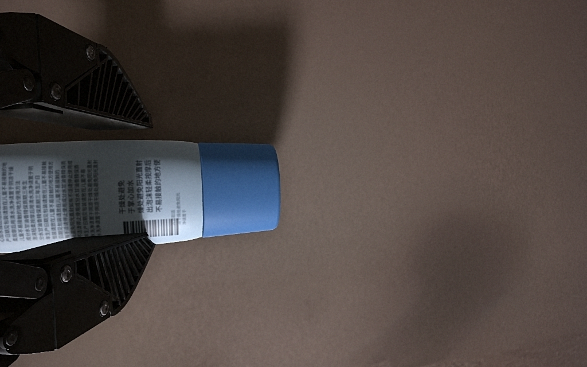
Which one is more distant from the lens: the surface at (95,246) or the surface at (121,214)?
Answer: The surface at (121,214) lies farther out.
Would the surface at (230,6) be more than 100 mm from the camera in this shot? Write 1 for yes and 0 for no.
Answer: 1
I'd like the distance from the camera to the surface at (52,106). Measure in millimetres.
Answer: Estimated at 127 mm.
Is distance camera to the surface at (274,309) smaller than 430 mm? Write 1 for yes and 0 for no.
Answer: 1
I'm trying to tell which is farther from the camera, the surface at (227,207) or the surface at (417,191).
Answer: I'd go with the surface at (417,191).
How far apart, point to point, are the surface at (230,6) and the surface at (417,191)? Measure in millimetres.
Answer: Around 151 mm, point to point.
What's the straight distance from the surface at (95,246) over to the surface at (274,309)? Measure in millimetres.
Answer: Somewhere around 115 mm.
